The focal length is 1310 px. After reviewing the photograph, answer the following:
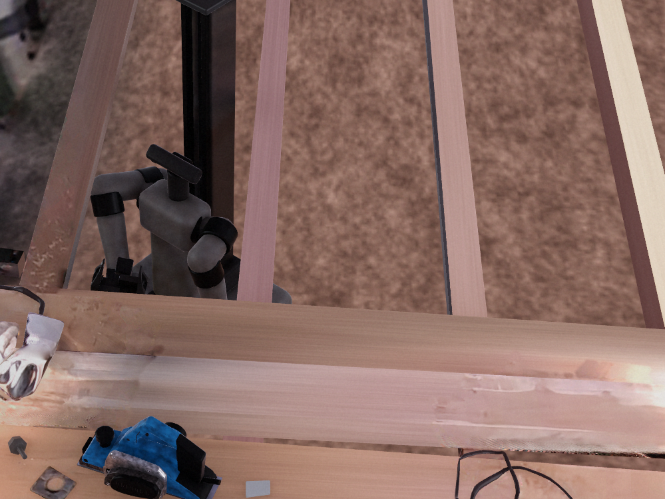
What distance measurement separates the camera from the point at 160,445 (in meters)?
2.576

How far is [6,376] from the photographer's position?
2.688 m

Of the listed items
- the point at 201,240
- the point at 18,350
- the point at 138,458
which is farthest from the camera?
the point at 201,240

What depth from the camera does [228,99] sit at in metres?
3.548

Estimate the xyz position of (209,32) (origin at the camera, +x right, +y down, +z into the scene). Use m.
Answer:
(-0.315, -0.554, 3.344)

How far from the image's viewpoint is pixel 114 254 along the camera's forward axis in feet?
12.016

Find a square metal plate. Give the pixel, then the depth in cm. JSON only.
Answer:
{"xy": [54, 482], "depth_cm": 259.9}

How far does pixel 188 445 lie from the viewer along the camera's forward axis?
253.4 centimetres

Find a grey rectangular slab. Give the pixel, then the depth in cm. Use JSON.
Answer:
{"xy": [251, 492], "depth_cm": 260.6}

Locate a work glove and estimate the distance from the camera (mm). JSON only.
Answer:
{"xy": [40, 334], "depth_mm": 2762}

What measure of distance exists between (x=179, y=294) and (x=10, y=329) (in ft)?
3.592

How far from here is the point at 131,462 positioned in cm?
254.7

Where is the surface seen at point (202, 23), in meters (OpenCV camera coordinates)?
(-0.330, -0.573, 3.317)

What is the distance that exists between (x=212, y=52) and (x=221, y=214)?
0.587m

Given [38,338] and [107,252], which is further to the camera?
[107,252]

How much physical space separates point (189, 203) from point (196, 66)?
408 mm

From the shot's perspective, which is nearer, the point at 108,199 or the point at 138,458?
the point at 138,458

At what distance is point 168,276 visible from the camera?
383.2 cm

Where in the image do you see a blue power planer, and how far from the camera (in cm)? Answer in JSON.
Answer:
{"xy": [140, 449], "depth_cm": 257.3}

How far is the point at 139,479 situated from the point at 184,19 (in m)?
1.317

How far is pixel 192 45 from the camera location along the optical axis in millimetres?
3414
